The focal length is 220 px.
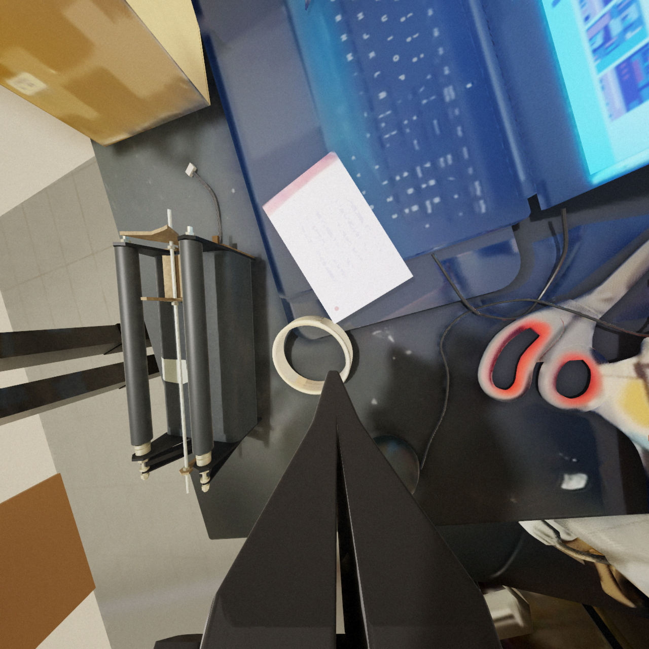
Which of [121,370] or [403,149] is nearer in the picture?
[403,149]

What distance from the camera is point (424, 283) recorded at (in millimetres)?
217

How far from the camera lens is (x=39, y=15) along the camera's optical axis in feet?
0.588

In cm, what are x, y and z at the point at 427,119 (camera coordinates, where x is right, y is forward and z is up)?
(8.9, 19.1, 17.8)

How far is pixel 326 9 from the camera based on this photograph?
0.202m

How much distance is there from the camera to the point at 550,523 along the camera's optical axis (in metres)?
0.365

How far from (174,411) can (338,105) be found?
355 mm

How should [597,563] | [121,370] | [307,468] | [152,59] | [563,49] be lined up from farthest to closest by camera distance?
[121,370], [597,563], [152,59], [563,49], [307,468]

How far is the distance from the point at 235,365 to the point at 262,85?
0.284m

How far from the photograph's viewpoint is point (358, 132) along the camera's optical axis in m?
0.204

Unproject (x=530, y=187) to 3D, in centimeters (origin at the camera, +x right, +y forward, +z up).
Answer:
(16.4, 17.5, 10.9)

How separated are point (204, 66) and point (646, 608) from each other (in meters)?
1.001

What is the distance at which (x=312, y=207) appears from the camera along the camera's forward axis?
0.211 m

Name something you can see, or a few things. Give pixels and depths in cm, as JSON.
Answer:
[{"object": "white notepad", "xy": [333, 268], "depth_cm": 21.1}, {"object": "cream tape roll", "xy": [286, 375], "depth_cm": 25.2}]

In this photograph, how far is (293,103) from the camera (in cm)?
21.5

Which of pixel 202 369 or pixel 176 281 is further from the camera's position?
pixel 176 281

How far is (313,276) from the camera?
217mm

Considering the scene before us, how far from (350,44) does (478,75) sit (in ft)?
0.380
